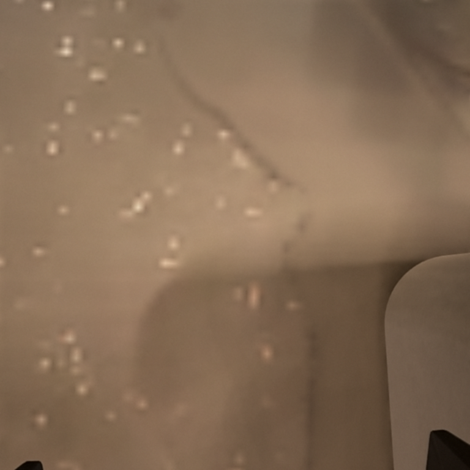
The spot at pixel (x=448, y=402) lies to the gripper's right.
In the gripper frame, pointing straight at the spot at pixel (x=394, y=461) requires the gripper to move down.
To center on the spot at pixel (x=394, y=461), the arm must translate right.
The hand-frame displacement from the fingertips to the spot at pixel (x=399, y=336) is 112 millimeters to the right, 114 millimeters down and 231 millimeters forward.
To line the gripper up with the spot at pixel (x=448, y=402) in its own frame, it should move 111 millimeters to the right and 101 millimeters down.
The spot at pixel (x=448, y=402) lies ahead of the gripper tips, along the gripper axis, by 147 millimeters.
